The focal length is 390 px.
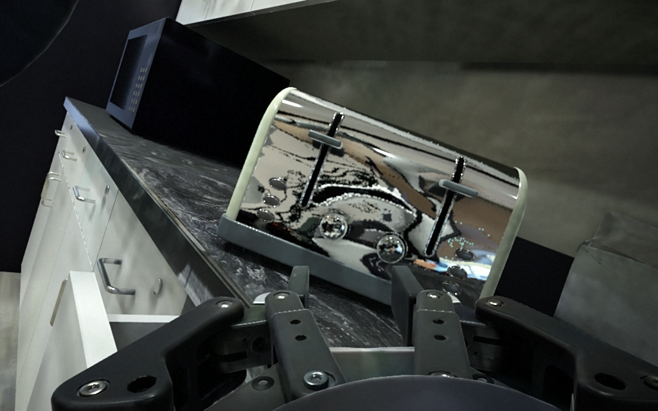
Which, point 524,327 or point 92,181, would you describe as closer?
point 524,327

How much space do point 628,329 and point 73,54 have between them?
2.039 meters

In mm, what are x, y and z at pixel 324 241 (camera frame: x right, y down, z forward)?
(-4, 34, 358)

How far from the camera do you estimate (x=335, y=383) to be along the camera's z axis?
78 mm

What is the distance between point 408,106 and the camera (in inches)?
40.01

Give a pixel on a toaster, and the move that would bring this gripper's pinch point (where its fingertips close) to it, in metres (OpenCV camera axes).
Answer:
(458,201), offset (0.107, -0.041, 0.169)

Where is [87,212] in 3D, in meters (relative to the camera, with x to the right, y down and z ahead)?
(-0.533, 0.015, 0.851)

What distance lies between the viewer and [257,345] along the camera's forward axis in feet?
0.422

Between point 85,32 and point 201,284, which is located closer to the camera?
point 201,284

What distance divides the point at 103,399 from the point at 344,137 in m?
0.305

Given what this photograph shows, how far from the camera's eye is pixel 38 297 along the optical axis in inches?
44.12

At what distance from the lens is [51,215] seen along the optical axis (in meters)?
1.312

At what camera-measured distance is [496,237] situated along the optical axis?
34.6cm

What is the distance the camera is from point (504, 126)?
807mm

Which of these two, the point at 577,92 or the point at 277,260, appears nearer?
the point at 277,260

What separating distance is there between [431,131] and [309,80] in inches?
24.30

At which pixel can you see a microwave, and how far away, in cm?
(201, 76), 116.1 cm

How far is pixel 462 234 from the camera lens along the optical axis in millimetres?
348

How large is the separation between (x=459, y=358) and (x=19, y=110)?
204.0 cm
